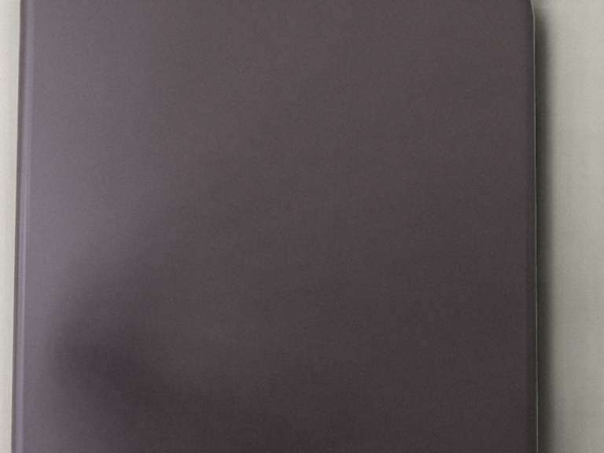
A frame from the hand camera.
Q: Quick one: depth of the surface at x=267, y=145? Tell me briefly.
A: Roughly 93 mm.
Q: Distance of the surface at x=470, y=237 from the lens? Tell me briefly.
A: 93 mm from the camera.
Q: Estimate depth: the surface at x=284, y=114. Tell me briefly.
A: 93 mm or so.
Q: What's the z-distance of the surface at x=5, y=377 from the camera? Tell me briefly.
A: Its depth is about 101 mm.
